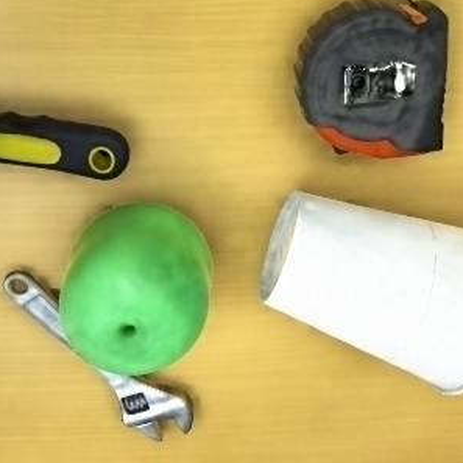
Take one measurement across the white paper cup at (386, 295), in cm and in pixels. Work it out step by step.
True size ≈ 7.1 cm
Edge pixels: (375, 355), (403, 215)
Size in the image = sqrt((403 - 375)^2 + (355 - 215)^2) = 143 px
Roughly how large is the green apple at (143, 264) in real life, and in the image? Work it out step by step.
True size ≈ 8.7 cm
Edge pixels: (116, 373), (158, 204)
Size in the image = sqrt((158 - 116)^2 + (373 - 204)^2) = 174 px
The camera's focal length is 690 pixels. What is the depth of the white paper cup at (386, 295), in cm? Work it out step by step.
Distance = focal length * true size / size in the image = 690 * 7.1 / 143 = 34.3 cm
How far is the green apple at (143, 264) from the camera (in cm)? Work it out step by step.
Distance = focal length * true size / size in the image = 690 * 8.7 / 174 = 34.5 cm
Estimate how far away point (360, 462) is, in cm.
46.7
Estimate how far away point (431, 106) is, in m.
0.33
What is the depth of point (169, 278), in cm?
33.0
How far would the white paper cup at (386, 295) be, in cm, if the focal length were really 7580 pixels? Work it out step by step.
Distance = focal length * true size / size in the image = 7580 * 7.1 / 143 = 376.3 cm
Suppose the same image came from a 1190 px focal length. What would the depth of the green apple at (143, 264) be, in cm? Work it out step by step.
Distance = focal length * true size / size in the image = 1190 * 8.7 / 174 = 59.5 cm
